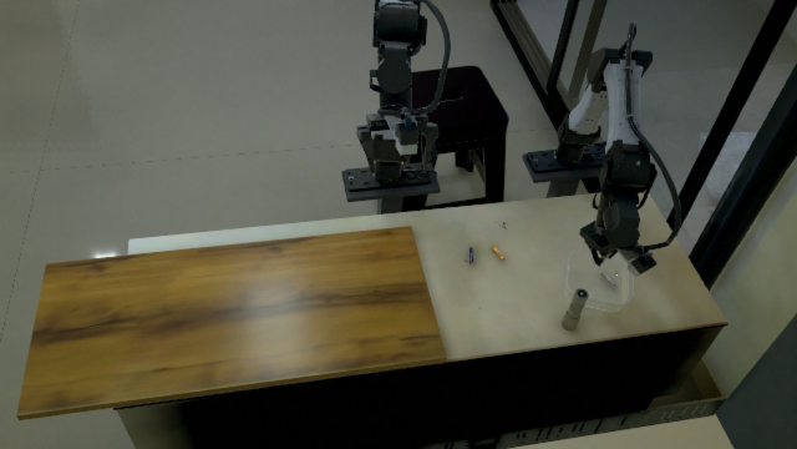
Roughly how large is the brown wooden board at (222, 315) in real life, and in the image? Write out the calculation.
Physical span ≈ 77.0 cm
Edges: (31, 342), (428, 287)
Apparent span = √((428 - 31)² + (342 - 287)²) = 401 px
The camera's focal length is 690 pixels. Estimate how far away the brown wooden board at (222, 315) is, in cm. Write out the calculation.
Distance = focal length × physical span / apparent span = 690 × 77.0 / 401 = 132.5 cm
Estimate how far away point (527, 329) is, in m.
1.403
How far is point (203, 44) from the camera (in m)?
2.796
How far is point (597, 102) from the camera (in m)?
1.470
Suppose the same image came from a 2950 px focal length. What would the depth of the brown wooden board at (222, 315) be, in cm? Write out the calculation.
Distance = focal length × physical span / apparent span = 2950 × 77.0 / 401 = 566.5 cm
